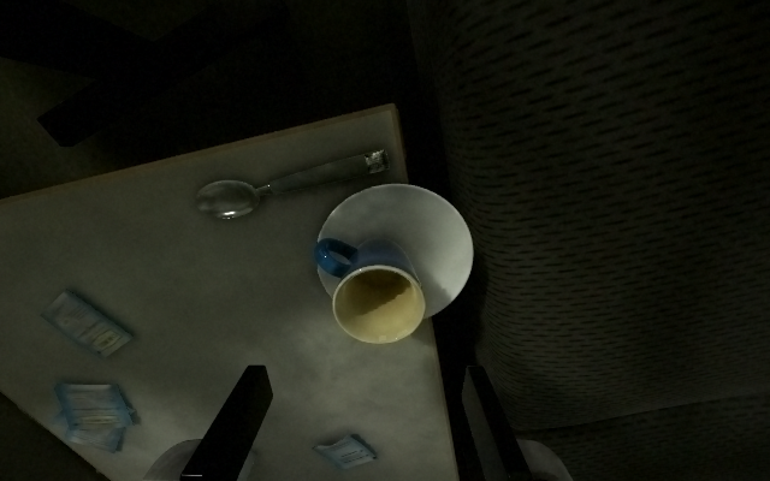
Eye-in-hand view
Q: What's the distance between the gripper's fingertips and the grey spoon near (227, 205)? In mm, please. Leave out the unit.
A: 178
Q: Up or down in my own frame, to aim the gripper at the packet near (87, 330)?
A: down
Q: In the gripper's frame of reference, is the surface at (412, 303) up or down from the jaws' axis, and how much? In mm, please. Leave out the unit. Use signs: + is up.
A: -11
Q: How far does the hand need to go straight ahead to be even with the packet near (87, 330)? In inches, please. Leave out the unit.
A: 4.4
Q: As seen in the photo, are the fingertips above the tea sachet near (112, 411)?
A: Yep
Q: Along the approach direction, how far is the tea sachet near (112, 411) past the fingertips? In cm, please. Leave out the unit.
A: 11.0
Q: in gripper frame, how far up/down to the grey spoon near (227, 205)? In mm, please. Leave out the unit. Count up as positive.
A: 49
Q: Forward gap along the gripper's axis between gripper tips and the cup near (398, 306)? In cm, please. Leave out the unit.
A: 6.7
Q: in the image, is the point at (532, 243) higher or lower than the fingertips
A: Higher
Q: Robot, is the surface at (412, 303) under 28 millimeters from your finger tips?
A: Nope
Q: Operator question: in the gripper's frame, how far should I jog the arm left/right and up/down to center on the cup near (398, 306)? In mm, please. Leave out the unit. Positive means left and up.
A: (-19, -22)
